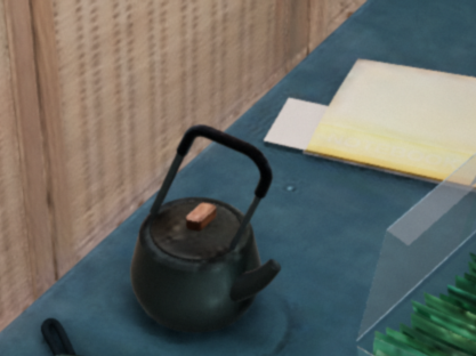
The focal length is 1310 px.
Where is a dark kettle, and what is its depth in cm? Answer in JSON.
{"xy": [192, 300], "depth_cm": 90.4}
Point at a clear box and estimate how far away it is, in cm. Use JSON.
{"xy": [427, 245], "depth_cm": 80.4}
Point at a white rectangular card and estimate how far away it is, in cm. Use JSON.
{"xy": [284, 130], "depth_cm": 110.7}
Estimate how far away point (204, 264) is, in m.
0.89
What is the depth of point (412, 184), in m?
1.06
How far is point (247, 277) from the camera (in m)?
0.90
